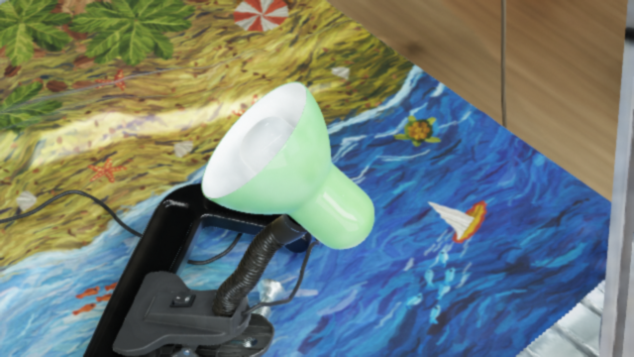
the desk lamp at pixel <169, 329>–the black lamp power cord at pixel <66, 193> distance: 0.8 ft
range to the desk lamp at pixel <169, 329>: 7.0 ft
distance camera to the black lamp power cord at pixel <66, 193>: 7.6 ft
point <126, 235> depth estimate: 7.5 ft
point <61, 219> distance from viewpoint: 7.5 ft
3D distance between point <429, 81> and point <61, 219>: 1.3 ft
